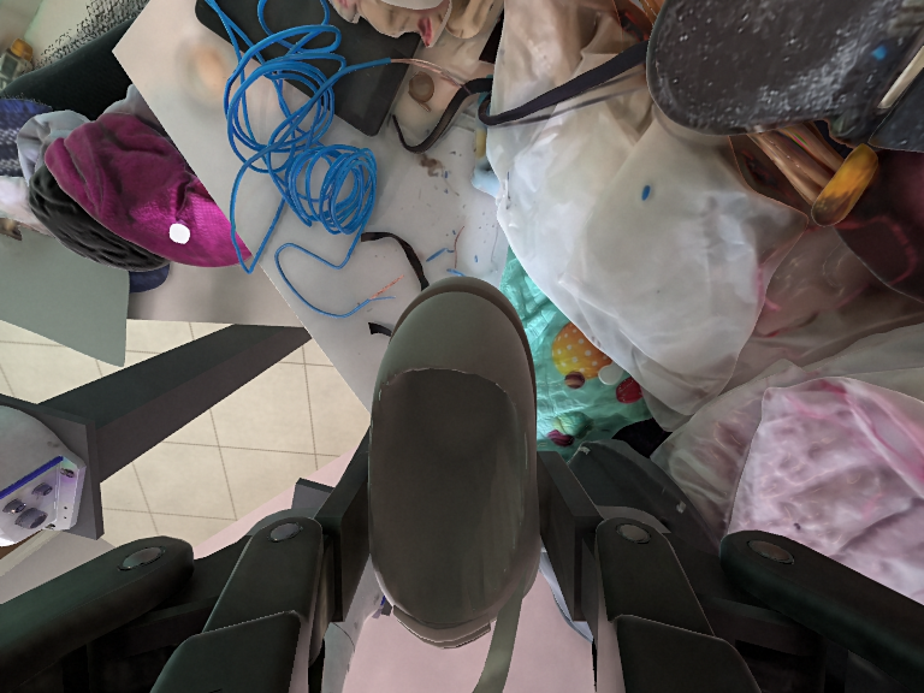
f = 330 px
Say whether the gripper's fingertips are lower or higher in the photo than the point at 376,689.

Higher

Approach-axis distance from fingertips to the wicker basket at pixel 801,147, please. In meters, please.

Roughly 0.056 m

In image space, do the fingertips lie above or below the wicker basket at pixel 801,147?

Below

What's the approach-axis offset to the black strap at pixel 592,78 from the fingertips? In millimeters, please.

Roughly 89 mm

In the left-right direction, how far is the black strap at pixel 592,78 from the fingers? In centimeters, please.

Right 7.2 cm

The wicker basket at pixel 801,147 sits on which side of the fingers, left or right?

Right

